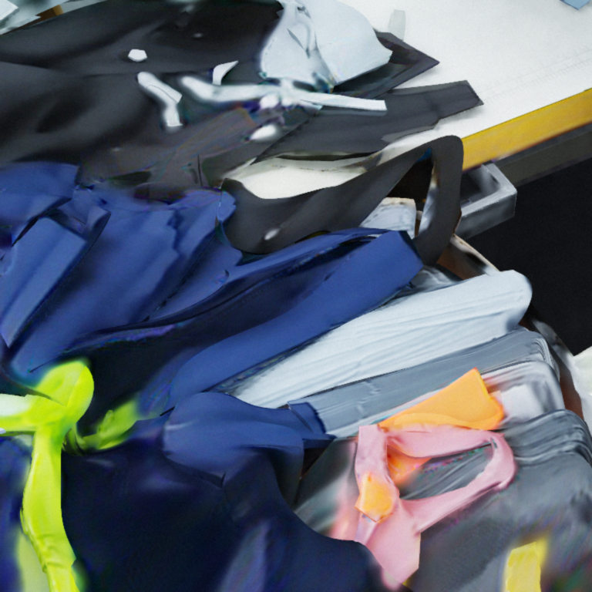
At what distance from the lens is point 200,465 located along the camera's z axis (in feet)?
2.029

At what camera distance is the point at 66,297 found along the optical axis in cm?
71.3

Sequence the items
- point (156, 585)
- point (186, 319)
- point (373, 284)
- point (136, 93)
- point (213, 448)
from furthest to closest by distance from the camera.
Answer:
point (136, 93)
point (373, 284)
point (186, 319)
point (213, 448)
point (156, 585)

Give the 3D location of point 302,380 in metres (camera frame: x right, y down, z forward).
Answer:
(0.004, 0.052, 0.704)

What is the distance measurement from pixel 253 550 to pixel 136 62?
0.443m

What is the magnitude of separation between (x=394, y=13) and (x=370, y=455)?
473mm

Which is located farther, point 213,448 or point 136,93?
point 136,93

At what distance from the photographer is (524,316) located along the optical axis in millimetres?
746

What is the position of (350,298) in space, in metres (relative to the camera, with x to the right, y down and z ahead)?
(0.035, 0.002, 0.749)

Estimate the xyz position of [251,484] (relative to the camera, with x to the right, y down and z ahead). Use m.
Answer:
(-0.023, 0.098, 0.599)

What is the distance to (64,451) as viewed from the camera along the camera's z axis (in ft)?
2.196

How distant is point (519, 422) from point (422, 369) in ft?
0.233

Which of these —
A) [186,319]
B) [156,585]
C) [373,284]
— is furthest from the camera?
[373,284]

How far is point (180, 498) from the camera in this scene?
0.612 meters

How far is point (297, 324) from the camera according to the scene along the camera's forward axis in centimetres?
72.7

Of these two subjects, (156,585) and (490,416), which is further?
(490,416)

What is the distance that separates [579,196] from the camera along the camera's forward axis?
5.626 ft

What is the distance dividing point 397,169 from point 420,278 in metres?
0.082

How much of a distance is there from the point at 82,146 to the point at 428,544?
0.400 metres

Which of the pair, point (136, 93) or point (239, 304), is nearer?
point (239, 304)

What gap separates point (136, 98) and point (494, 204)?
0.928 feet

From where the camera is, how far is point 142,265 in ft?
2.494

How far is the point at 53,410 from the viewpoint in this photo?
2.168 ft
